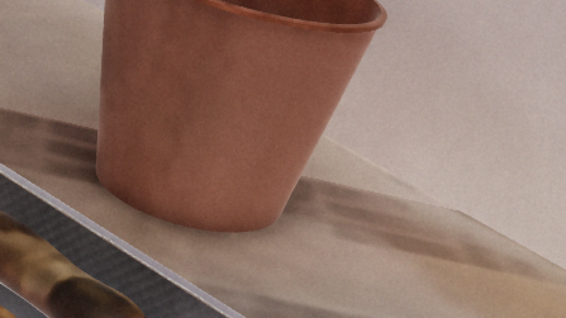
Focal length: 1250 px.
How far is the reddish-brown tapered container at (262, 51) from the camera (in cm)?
52.5
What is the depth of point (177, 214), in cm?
52.2
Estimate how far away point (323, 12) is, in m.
0.583
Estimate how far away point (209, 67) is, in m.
0.491
